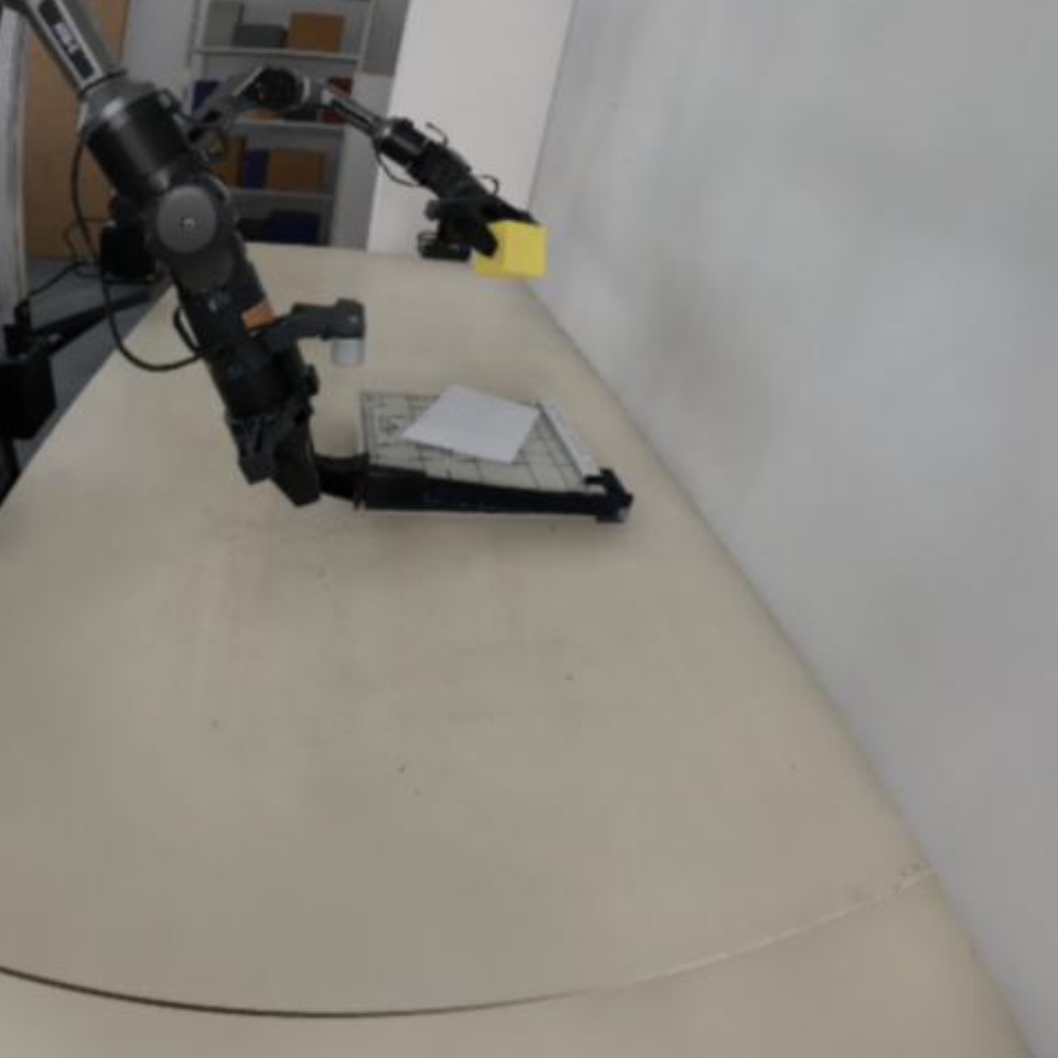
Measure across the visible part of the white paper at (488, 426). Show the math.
True size ≈ 10.4 cm
Edge pixels: (426, 410), (526, 436)
Apparent size = √((526 − 426)² + (436 − 410)²) = 103 px
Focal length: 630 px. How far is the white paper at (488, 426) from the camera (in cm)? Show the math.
Depth = focal length × true size / apparent size = 630 × 10.4 / 103 = 63.6 cm
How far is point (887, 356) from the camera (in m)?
0.410
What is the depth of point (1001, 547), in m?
0.312
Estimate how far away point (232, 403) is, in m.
0.399
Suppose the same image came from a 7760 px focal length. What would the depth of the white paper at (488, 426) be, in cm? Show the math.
Depth = focal length × true size / apparent size = 7760 × 10.4 / 103 = 783.5 cm
